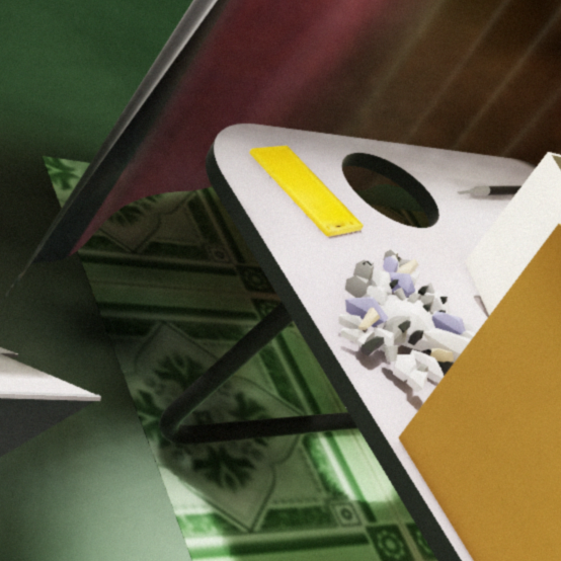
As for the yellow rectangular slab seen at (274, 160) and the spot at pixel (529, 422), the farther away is the yellow rectangular slab seen at (274, 160).
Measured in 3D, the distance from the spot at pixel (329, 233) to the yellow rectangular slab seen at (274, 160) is 0.073 metres.
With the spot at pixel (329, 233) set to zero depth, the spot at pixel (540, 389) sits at -0.199 metres.
